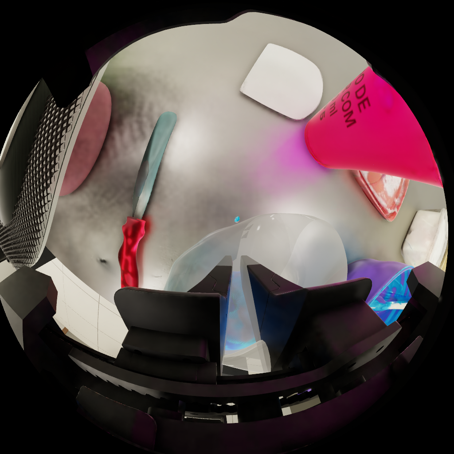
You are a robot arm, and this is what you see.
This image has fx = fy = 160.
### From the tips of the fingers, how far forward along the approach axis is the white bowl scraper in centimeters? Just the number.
5.9

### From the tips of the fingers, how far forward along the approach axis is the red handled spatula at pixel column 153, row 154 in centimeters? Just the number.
5.4

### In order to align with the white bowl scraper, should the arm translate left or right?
right

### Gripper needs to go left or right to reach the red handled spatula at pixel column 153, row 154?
left

